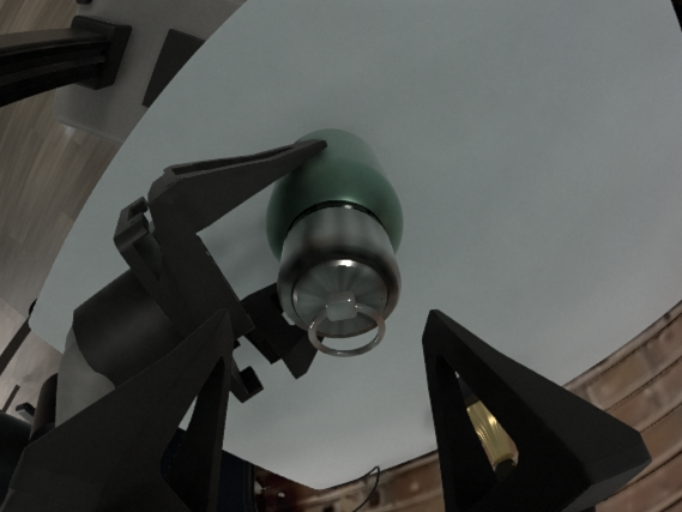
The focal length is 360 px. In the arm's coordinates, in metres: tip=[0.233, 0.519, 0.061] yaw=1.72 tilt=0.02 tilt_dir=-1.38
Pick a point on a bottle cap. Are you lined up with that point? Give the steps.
Bottle cap: pixel (343, 287)
Spot straight below the gripper: (329, 315)
Error right in the image ~ 0.004 m
Error up in the image ~ 0.008 m
Image right, in the arm's axes = (cos(yaw), sin(yaw)) = (cos(1.72), sin(1.72)) = (-0.149, 0.989)
Image up, in the arm's axes = (-sin(yaw), cos(yaw)) = (-0.989, -0.149)
Move = error right * image right + error up * image up = 0.004 * (-0.149, 0.989) + 0.008 * (-0.989, -0.149) = (-0.009, 0.003) m
Goal = tip + move = (0.233, 0.519) + (-0.009, 0.003) = (0.224, 0.522) m
Length of the move = sqrt((-0.009)**2 + 0.003**2) = 0.009 m
Lined up (within 0.02 m)? 0.009 < 0.02, so yes
